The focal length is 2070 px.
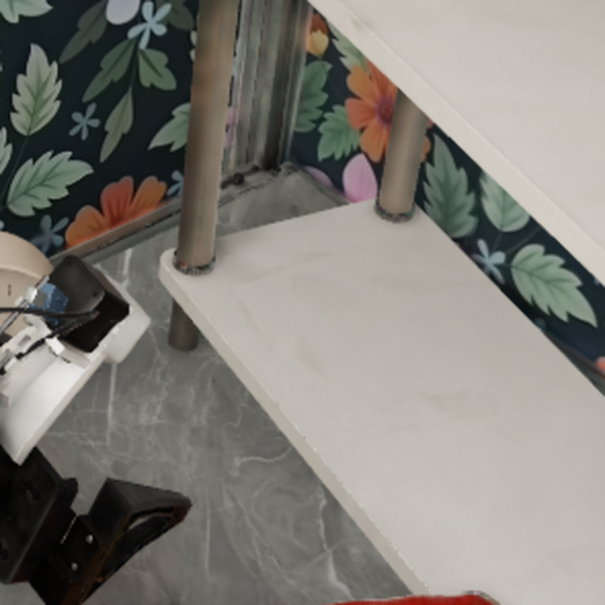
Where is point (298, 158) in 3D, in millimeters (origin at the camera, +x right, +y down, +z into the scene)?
(-3, -112, 1630)

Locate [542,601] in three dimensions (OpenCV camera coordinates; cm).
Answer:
(13.5, 16.9, 116.5)

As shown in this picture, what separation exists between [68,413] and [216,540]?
14.4cm

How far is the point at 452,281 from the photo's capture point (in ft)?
4.56

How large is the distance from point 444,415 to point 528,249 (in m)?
0.24

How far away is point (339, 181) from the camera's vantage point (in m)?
1.60

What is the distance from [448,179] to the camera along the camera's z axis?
151.7cm

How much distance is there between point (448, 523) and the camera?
3.954 ft

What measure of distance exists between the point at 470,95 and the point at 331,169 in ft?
1.87

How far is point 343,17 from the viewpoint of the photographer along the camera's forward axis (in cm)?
109.4

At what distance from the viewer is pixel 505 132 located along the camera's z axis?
101.5cm

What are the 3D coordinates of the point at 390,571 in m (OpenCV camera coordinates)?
(0.054, 0.164, 1.264)

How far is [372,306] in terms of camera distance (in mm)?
1358

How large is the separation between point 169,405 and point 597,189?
45.3 centimetres

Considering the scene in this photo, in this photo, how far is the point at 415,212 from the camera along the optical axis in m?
1.45

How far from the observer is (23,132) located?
4.796ft
